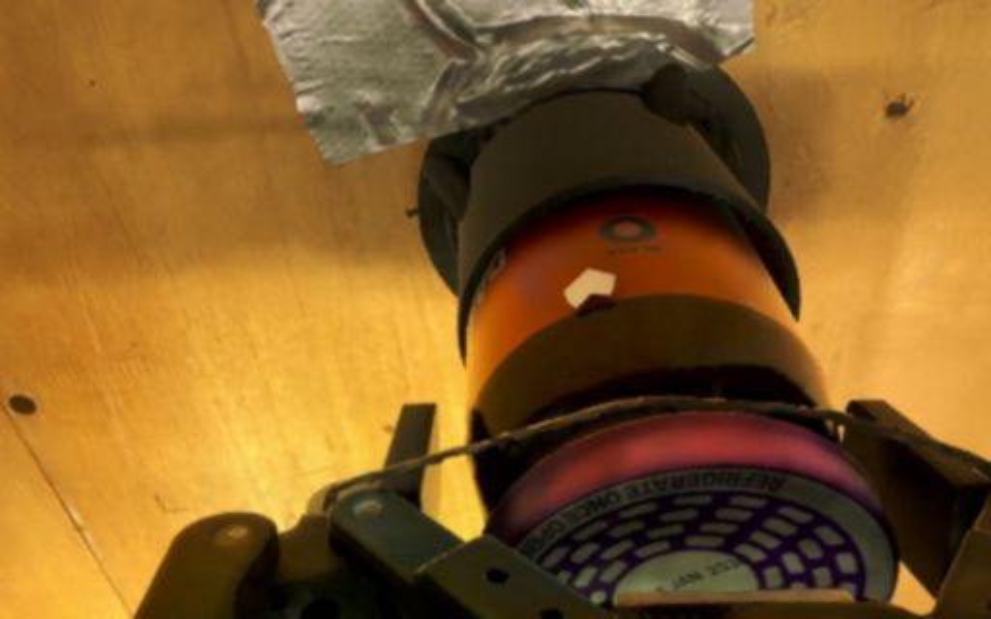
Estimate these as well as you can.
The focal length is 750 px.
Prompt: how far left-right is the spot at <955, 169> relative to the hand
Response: From here, 10.8 centimetres right.

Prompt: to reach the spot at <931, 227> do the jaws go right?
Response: Yes.

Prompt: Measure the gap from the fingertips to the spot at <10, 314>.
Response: My estimate: 21.0 centimetres.

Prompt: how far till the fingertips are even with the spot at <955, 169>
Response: Around 6.9 centimetres to go.

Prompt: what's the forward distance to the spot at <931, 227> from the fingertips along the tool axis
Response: 7.5 centimetres or so.

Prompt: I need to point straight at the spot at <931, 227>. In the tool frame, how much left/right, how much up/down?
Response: Go 10.8 centimetres right and 3.1 centimetres up.

